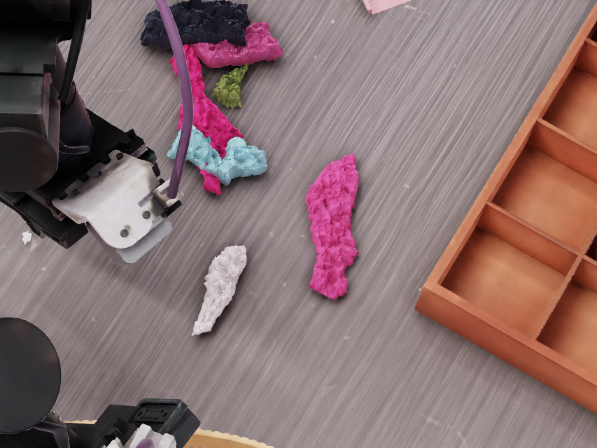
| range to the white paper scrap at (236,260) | 1.65 m. |
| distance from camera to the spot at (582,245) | 1.70 m. |
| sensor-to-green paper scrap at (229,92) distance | 1.72 m. |
